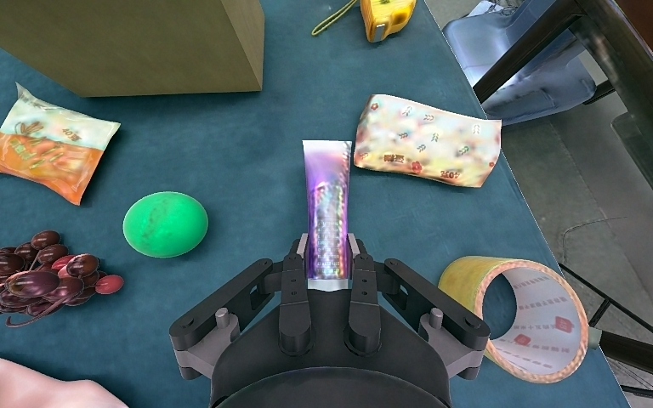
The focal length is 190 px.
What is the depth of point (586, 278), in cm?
92.5
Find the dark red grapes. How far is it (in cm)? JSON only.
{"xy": [37, 295], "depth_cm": 14.0}
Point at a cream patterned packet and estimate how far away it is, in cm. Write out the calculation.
Pixel: (434, 155)
Edge pixels: (358, 128), (498, 156)
Span in the image = sqrt((498 - 358)^2 + (156 - 128)^2) = 143 px
Physical span: about 15.4 cm
Depth = focal length * physical span / span in the image = 190 * 15.4 / 143 = 20.5 cm
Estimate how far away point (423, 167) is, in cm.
20.8
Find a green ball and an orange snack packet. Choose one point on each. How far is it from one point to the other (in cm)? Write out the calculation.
Green ball: pixel (144, 224), depth: about 15.6 cm
Orange snack packet: pixel (77, 148), depth: about 21.6 cm
Offset in the image plane: about 15.5 cm
Depth offset = 21.6 - 15.6 = 6.0 cm
Distance = sqrt(offset in the image plane^2 + depth offset^2) = sqrt(15.5^2 + 6.0^2) = 16.6 cm
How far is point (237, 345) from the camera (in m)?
0.073
